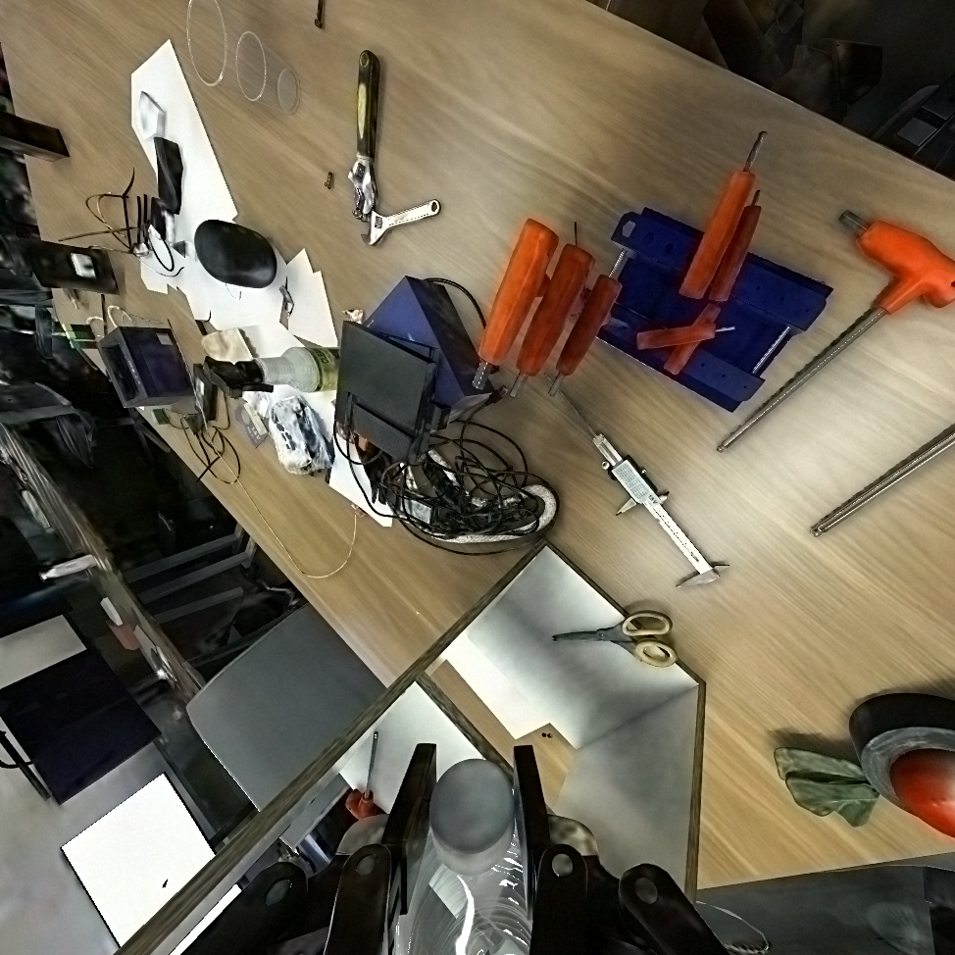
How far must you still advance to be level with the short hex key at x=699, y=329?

Still 0.176 m.

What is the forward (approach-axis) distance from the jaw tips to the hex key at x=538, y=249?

Still 0.121 m.

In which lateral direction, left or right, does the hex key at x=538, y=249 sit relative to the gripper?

Pretty sure it's right.

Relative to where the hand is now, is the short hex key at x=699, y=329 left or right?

Looks like right.

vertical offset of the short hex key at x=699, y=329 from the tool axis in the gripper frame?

You'd move 0.219 m up.

